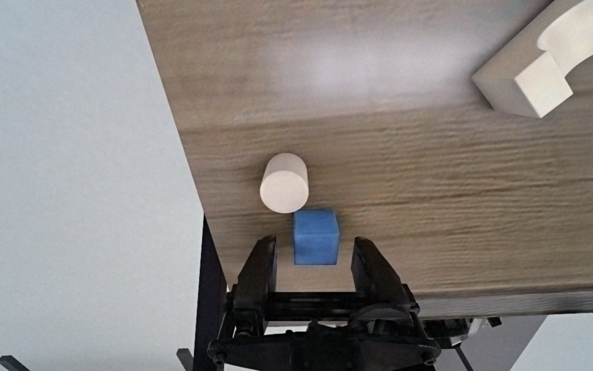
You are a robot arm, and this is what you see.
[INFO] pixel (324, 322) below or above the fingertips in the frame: Below.
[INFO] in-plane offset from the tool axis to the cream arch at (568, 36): Right: 4.7 inches and up: 4.9 inches.
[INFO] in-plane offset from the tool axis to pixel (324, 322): Right: 0.7 inches and down: 5.0 inches.
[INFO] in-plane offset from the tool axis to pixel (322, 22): Right: 0.1 inches and up: 5.3 inches.
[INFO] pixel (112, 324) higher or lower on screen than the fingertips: Lower.
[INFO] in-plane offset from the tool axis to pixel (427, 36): Right: 2.3 inches and up: 5.0 inches.
